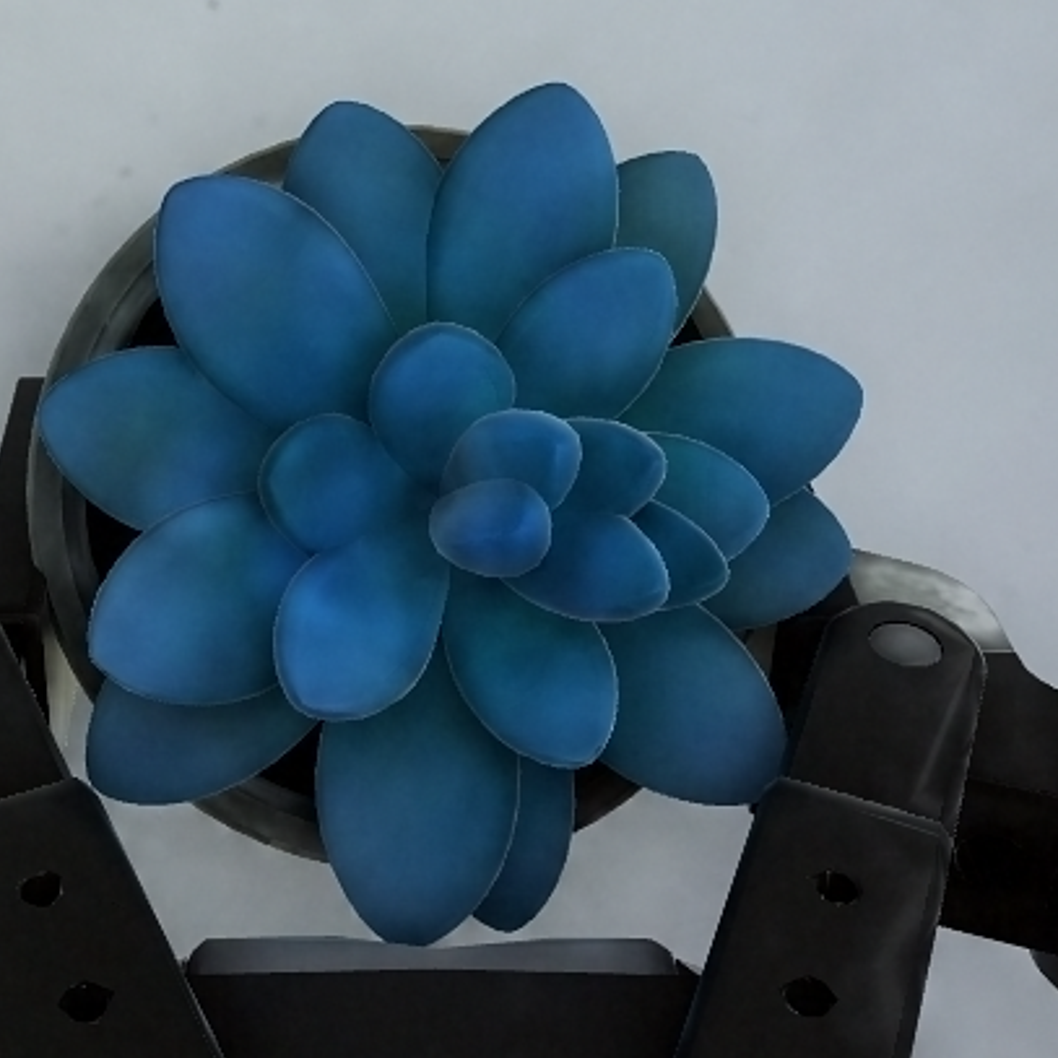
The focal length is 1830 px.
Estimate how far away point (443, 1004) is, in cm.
10.9
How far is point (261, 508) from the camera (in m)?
0.138
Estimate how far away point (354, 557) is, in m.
0.137
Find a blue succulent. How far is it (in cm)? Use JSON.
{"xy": [360, 490], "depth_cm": 14.0}
